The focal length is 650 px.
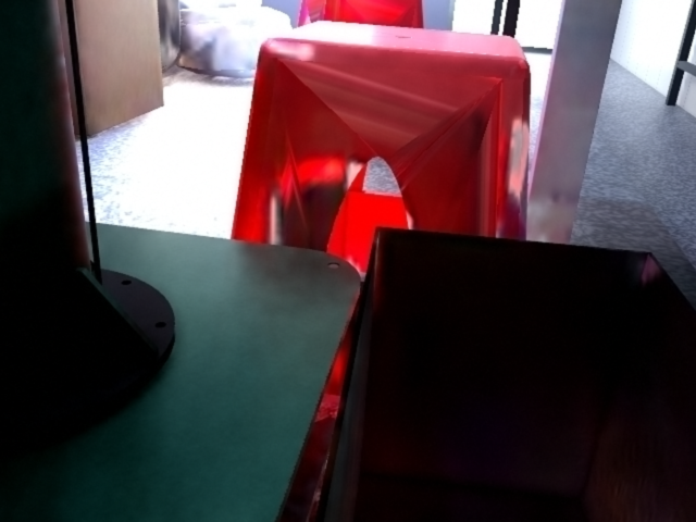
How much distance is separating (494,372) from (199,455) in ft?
1.162

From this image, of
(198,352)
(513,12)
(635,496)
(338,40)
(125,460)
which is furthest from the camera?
(513,12)

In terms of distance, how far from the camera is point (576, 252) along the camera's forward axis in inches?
23.68

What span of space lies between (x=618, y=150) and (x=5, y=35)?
217.2cm

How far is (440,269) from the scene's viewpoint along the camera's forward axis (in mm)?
625

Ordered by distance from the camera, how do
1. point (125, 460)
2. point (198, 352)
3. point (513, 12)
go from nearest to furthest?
point (125, 460) < point (198, 352) < point (513, 12)

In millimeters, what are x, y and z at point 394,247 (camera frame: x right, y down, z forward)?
(45, -13, 621)

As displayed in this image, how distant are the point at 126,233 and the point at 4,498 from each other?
1.282 feet

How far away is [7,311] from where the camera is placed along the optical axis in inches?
17.14

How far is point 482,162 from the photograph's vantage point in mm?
704

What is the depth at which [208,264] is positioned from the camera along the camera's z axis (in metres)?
0.661

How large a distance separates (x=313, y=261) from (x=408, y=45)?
0.272 m

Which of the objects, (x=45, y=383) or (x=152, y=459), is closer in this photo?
(x=152, y=459)

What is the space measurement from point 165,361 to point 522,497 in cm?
44.3

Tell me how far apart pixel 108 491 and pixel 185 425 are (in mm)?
68

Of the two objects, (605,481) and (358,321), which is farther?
(605,481)

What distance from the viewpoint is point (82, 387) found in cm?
45.2

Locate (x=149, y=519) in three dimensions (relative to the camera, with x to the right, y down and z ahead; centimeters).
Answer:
(-11.1, 14.5, 36.4)

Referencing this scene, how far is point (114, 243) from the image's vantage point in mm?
697

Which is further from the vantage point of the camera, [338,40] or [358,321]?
[338,40]

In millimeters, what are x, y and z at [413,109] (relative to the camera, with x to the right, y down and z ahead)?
(72, -165, 701)

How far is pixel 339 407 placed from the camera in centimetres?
36.7

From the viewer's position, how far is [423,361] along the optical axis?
67.1 centimetres
